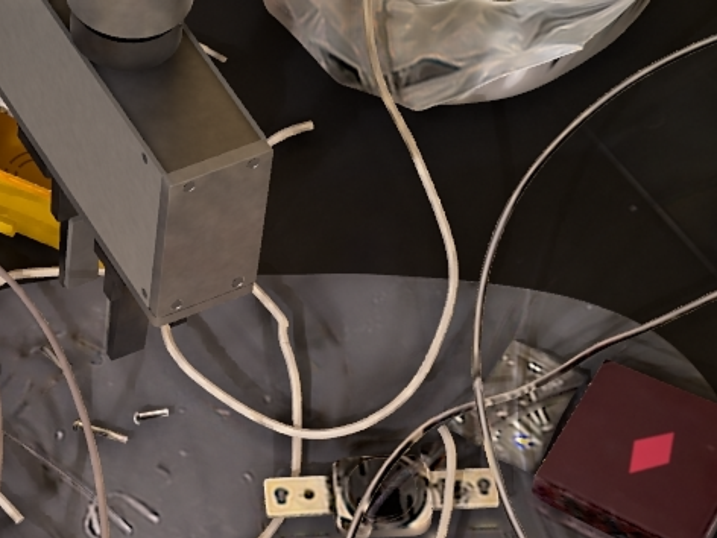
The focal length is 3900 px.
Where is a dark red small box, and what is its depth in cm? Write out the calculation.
Location: (658, 473)
Opposite edges: (609, 534), (681, 390)
Span in the image = sqrt((681 - 609)^2 + (534 - 390)^2) = 161 px
Real span: about 7.0 cm
Distance from the camera = focal length * real span / span in the image = 3900 * 7.0 / 161 = 169.6 cm
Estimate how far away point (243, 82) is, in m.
1.723
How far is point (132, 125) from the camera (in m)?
1.434
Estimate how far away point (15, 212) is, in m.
1.664
